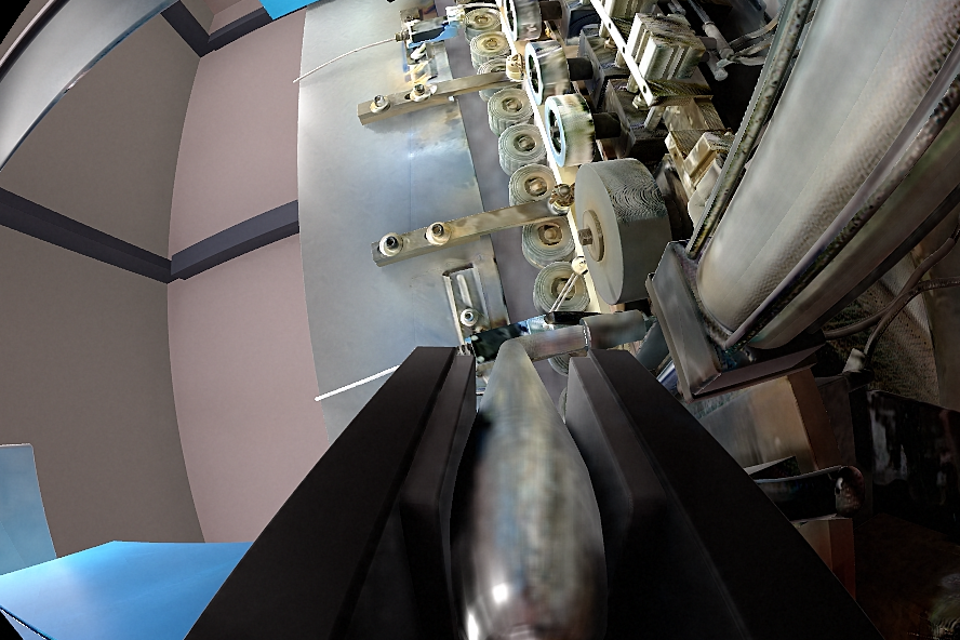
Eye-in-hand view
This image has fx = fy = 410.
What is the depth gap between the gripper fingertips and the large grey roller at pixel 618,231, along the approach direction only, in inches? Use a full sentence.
The approach depth from the fingertips to the large grey roller at pixel 618,231 is about 9.0 in.

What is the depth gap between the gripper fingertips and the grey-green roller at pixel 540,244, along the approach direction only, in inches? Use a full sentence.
The approach depth from the fingertips to the grey-green roller at pixel 540,244 is about 15.0 in.

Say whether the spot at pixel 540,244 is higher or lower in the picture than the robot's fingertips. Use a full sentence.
In the picture, the spot at pixel 540,244 appears higher than the robot's fingertips.

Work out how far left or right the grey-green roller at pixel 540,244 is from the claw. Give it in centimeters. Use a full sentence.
The lateral shift required before the jaws line up with the grey-green roller at pixel 540,244 is 3.0 cm right.

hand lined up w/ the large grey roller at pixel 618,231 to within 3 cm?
no

